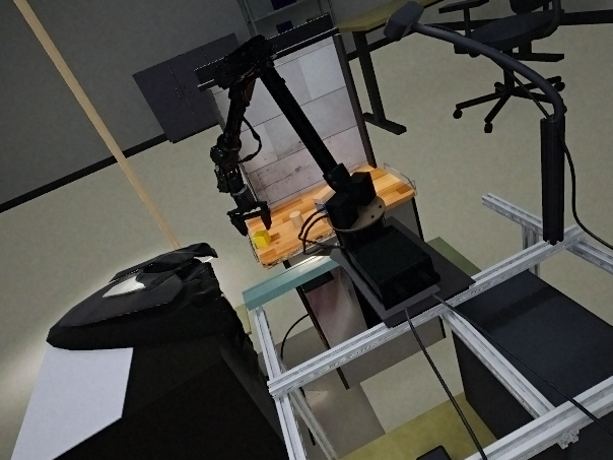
<question>Relative to the camera, is the spot at pixel [501, 279] farther off than the spot at pixel [239, 385]? (yes/no)</question>
<answer>no</answer>
<question>Identify the one closer to the camera: the spot at pixel [570, 420] or the spot at pixel [208, 457].</question>
<answer>the spot at pixel [570, 420]</answer>
<question>How far off is the spot at pixel [216, 74] from whoever took this picture?</question>
<answer>557 mm</answer>
